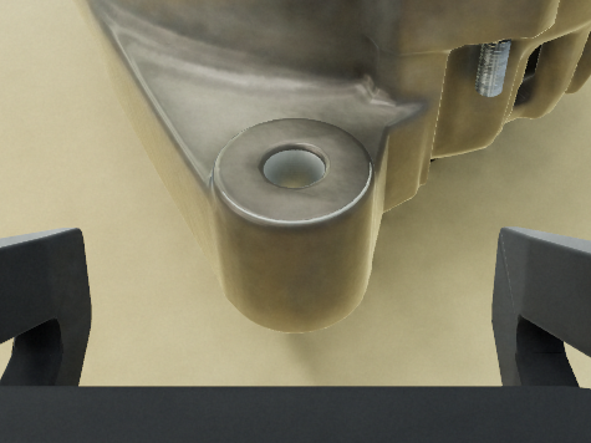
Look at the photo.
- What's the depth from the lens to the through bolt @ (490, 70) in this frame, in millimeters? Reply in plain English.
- In this image, the depth of the through bolt @ (490, 70) is roughly 156 millimeters.
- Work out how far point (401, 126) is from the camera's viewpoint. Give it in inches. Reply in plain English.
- Point (401, 126) lies at roughly 6.1 inches from the camera.
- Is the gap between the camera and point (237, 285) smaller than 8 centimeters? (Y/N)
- N
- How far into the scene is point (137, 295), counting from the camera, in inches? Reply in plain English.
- The camera sees point (137, 295) at a depth of 8.0 inches.
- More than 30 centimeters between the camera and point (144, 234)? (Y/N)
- N
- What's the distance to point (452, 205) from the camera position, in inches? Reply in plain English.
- The depth of point (452, 205) is 8.7 inches.
